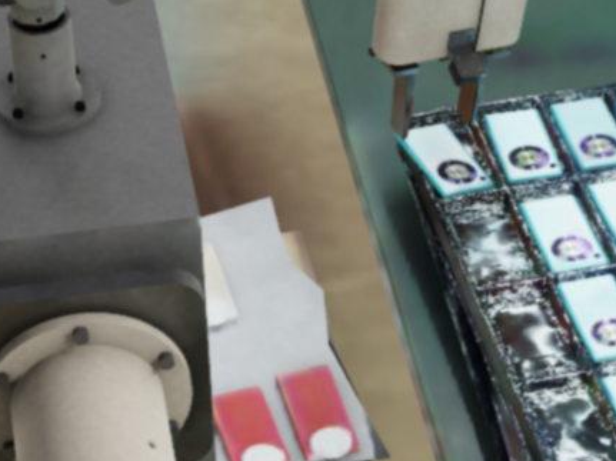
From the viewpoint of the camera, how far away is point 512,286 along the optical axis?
230.2 centimetres

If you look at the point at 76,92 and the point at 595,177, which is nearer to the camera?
the point at 76,92

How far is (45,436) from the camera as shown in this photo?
1.462 m

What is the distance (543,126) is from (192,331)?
1018mm

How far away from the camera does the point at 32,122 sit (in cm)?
159.1

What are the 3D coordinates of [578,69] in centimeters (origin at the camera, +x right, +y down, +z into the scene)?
(28.9, -17.3, 269.5)

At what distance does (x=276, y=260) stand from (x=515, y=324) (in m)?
0.471

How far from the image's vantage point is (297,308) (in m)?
2.624

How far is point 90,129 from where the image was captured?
1595 millimetres

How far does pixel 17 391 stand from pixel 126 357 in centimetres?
6.9

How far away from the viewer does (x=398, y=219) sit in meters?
2.507

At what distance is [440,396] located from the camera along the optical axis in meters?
2.309

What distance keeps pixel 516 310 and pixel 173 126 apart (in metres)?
0.758

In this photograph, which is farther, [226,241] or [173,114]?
[226,241]

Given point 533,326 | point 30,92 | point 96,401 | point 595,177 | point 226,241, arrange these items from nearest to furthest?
point 96,401, point 30,92, point 533,326, point 595,177, point 226,241

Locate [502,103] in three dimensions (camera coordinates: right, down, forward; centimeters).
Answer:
(19.4, -12.7, 251.2)

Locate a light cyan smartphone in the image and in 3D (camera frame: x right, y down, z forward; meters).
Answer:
(449, 156), at (0.138, -0.072, 2.447)

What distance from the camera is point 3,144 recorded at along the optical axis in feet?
5.199
